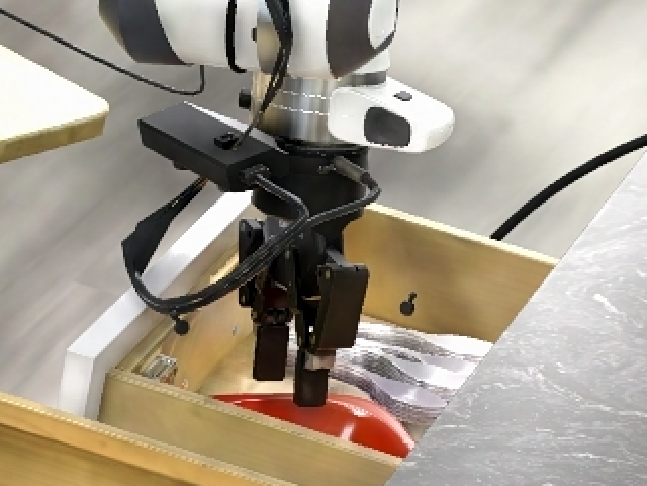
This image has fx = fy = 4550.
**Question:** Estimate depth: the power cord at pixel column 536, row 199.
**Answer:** Close to 11 feet.

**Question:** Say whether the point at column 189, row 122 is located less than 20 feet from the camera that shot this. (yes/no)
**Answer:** Yes.

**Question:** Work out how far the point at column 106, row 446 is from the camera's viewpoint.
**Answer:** About 9 feet.

